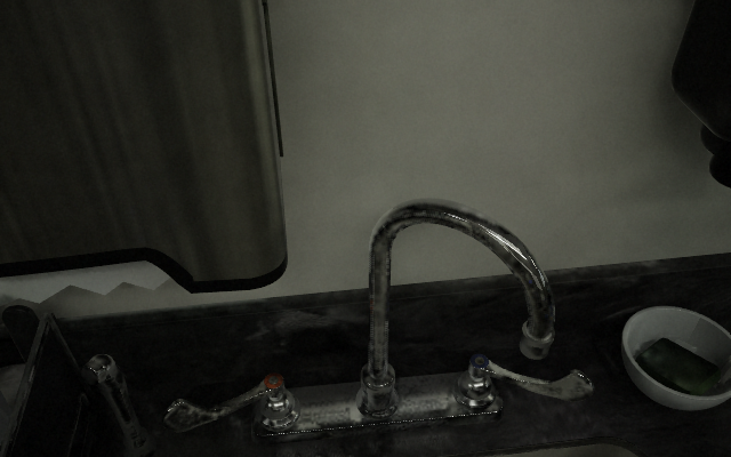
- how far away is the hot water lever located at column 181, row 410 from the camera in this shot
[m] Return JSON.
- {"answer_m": 0.562}
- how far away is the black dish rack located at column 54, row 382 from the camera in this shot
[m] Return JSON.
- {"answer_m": 0.557}
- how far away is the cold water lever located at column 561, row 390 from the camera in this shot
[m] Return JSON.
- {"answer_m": 0.600}
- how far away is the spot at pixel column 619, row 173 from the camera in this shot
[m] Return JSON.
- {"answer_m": 0.604}
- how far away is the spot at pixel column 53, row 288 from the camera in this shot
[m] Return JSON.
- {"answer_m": 0.405}
